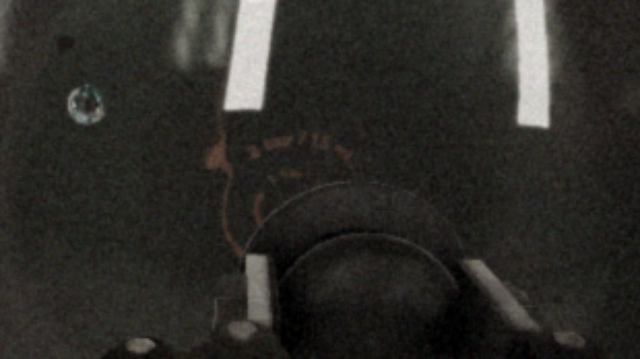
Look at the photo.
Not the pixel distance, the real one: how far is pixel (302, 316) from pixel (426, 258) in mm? 30
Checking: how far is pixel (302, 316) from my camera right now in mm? 146
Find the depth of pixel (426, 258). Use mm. 150
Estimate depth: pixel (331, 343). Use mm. 146
